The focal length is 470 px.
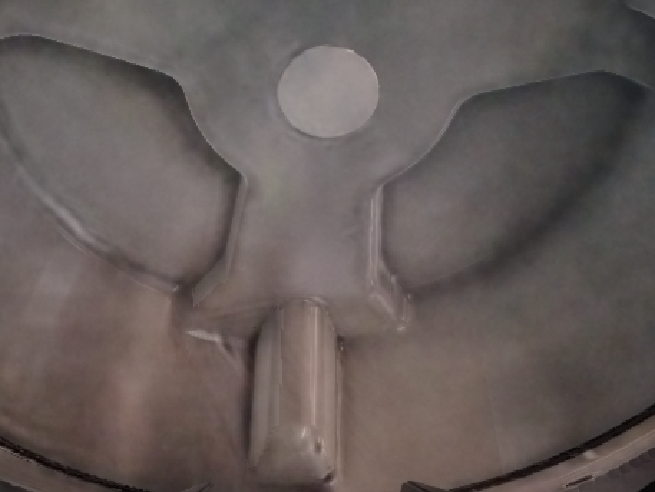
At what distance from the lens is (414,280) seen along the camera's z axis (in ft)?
0.64

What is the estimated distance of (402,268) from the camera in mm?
188

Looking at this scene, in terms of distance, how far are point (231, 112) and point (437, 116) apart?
5.5cm

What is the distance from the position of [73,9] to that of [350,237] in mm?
105

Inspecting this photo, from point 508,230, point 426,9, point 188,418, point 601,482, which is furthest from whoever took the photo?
point 508,230

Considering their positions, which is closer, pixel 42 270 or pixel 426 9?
pixel 426 9

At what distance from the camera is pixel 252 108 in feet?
0.38

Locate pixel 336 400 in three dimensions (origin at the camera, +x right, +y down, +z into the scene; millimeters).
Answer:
(4, 58, 172)

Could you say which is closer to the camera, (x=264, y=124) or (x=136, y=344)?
(x=264, y=124)

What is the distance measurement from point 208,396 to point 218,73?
114 millimetres

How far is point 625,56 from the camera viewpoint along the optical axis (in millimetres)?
108

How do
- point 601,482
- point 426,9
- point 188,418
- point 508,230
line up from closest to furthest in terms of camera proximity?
point 426,9
point 601,482
point 188,418
point 508,230

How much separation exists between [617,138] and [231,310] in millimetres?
157

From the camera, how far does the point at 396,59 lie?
0.355 ft

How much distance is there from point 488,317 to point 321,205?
8.4 cm

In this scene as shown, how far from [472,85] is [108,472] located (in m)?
0.16

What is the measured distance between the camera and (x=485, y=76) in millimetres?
112

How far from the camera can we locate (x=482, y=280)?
0.19 m

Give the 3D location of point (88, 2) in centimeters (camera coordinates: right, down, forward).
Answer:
(-5.6, -5.7, 9.1)

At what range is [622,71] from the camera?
0.369 feet

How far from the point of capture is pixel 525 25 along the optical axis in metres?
0.10

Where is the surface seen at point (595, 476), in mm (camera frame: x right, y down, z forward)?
(88, 76, 124)

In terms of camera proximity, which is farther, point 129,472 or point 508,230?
point 508,230
